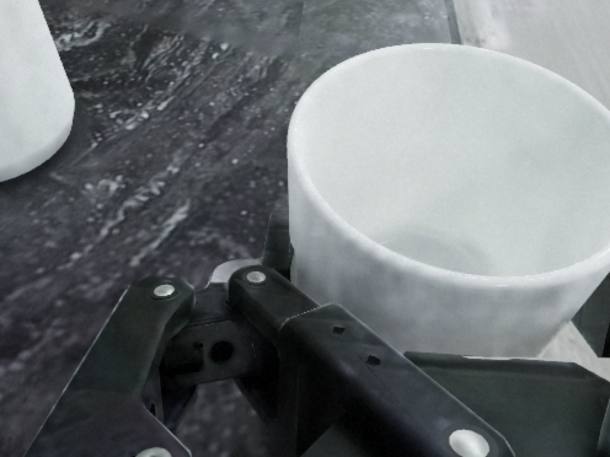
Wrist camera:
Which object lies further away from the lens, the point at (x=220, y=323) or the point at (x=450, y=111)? The point at (x=450, y=111).
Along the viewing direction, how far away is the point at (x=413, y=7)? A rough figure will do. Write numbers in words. Thirty-four centimetres.
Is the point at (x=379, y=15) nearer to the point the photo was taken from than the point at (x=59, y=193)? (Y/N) N.
